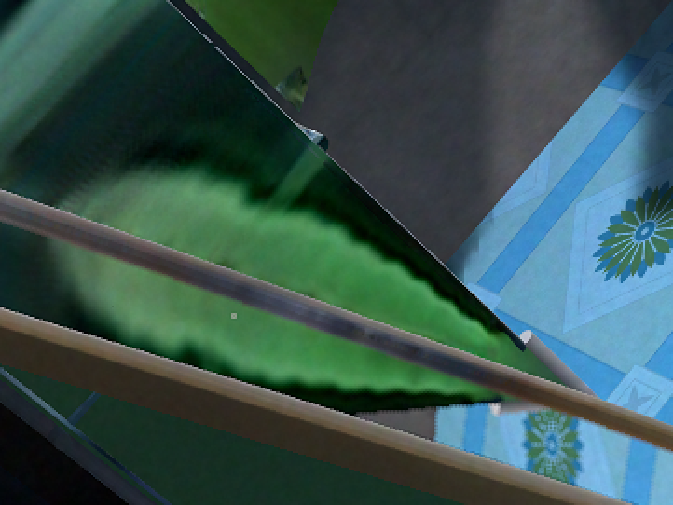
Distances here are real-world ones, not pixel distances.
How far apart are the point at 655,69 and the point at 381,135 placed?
29.5 centimetres

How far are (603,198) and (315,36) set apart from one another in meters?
0.38

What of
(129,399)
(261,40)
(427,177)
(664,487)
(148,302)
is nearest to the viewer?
(129,399)

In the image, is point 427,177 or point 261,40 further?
point 427,177

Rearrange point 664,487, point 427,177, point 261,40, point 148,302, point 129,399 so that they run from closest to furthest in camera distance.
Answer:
point 129,399, point 148,302, point 664,487, point 261,40, point 427,177

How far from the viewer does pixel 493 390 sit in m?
1.50

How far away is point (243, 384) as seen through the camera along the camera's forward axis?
1.11 metres

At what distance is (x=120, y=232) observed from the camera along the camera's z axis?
1.46 m

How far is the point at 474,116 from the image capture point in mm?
2288

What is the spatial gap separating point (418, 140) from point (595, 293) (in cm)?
27.5

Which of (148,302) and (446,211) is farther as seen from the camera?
(446,211)

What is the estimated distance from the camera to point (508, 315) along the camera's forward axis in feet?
7.17

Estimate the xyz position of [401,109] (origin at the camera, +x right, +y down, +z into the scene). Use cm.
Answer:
(6.6, -14.6, 225.2)

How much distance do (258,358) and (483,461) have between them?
153 mm

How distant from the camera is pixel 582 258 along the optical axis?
216.1cm

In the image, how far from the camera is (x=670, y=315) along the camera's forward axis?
79.19 inches

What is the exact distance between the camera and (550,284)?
2.17m

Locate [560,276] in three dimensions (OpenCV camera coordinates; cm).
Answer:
(21.9, 2.4, 216.7)

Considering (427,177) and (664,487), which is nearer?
(664,487)

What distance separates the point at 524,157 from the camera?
2.33m

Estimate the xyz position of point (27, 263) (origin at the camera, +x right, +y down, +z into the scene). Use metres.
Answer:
(-0.174, 0.006, 1.248)

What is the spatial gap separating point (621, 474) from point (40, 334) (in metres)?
0.47

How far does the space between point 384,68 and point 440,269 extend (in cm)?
68.1
